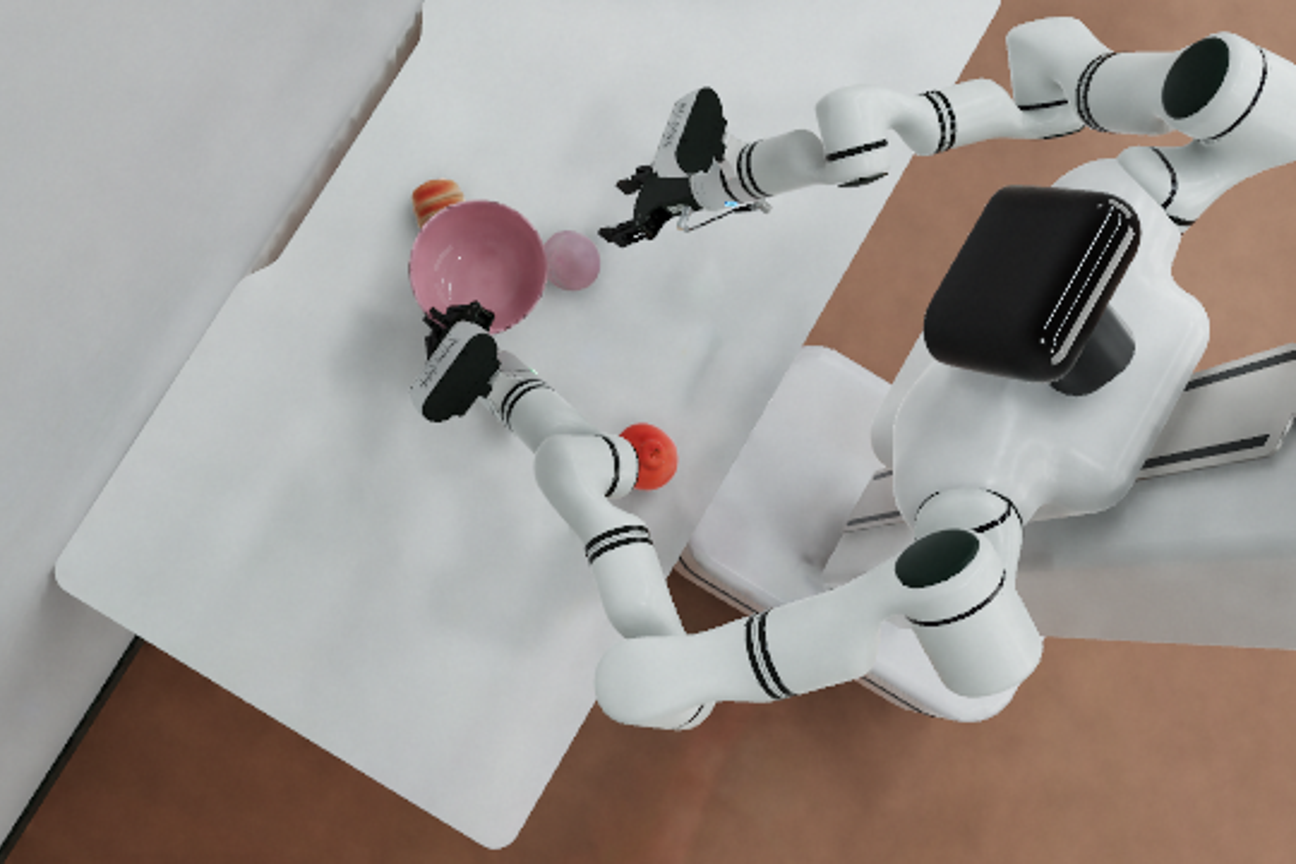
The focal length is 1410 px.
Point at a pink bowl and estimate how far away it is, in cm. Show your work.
Location: (514, 265)
Endpoints: (410, 255), (546, 276)
Size in pixels = √((546 - 410)² + (276 - 255)²) = 138 px
True size ≈ 14.9 cm
Distance = focal length · true size / size in pixels = 1410 · 14.9 / 138 = 152.2 cm
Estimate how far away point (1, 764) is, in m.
1.881
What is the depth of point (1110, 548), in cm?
114.9
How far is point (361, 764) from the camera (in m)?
1.570
